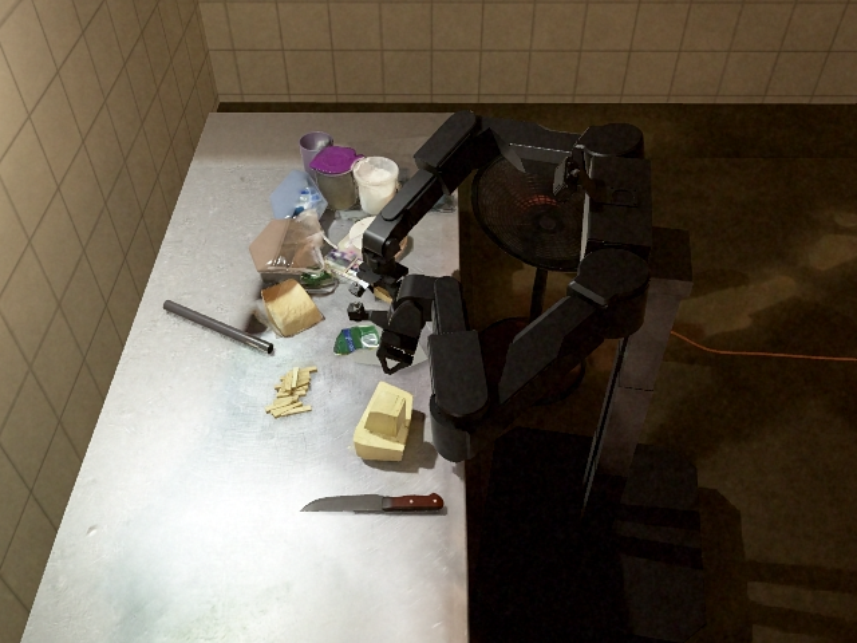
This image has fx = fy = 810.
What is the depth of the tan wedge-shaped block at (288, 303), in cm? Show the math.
True span ≈ 12.6 cm
Opposite edges: (279, 284), (301, 330)
Span in pixels = √((301 − 279)² + (330 − 284)²) = 51 px
Distance from the camera = focal length × true span ÷ span in pixels = 810 × 12.6 ÷ 51 = 200.1 cm
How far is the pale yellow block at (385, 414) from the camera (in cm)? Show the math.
True span ≈ 16.1 cm
Opposite edges: (374, 459), (393, 386)
Span in pixels = √((393 − 374)² + (459 − 386)²) = 75 px
Distance from the camera = focal length × true span ÷ span in pixels = 810 × 16.1 ÷ 75 = 173.9 cm
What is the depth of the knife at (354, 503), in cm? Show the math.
True span ≈ 26.1 cm
Opposite edges: (306, 504), (443, 502)
Span in pixels = √((443 − 306)² + (504 − 502)²) = 137 px
Distance from the camera = focal length × true span ÷ span in pixels = 810 × 26.1 ÷ 137 = 154.3 cm
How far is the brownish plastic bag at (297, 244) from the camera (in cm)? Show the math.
True span ≈ 19.1 cm
Opposite edges: (251, 258), (326, 237)
Span in pixels = √((326 − 251)² + (258 − 237)²) = 78 px
Distance from the camera = focal length × true span ÷ span in pixels = 810 × 19.1 ÷ 78 = 198.3 cm
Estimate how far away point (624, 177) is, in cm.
152.5
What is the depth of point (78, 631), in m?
1.39
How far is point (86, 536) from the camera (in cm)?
150.5
